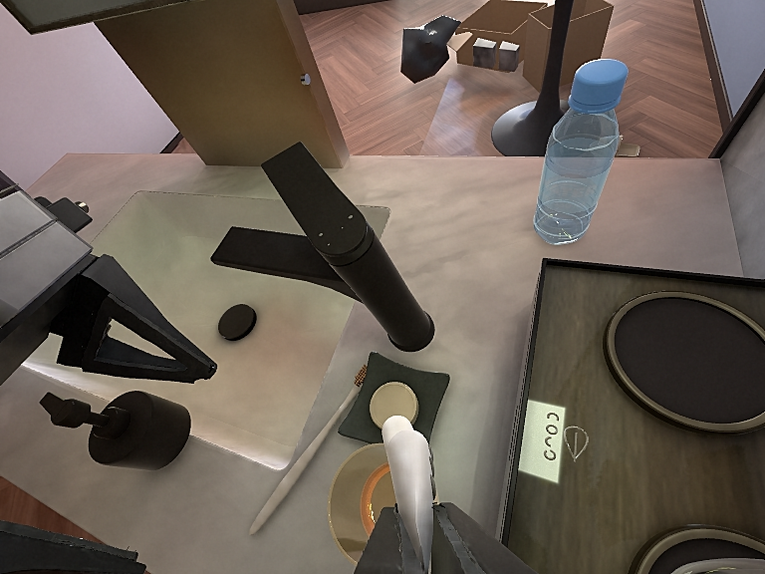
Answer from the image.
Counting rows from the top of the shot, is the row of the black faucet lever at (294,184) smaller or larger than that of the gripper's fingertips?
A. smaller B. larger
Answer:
A.
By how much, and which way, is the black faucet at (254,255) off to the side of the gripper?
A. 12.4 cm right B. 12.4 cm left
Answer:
B.
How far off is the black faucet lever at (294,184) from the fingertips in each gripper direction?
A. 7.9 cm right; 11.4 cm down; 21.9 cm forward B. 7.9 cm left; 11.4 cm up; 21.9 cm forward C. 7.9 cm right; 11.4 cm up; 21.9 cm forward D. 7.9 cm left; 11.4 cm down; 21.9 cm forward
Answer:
B.
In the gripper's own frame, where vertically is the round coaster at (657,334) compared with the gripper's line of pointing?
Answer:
0.6 cm up
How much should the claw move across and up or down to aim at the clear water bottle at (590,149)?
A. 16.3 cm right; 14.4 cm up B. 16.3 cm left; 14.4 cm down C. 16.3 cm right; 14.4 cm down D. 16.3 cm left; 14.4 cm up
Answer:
A.
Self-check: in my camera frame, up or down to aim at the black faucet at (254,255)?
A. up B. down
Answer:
A.
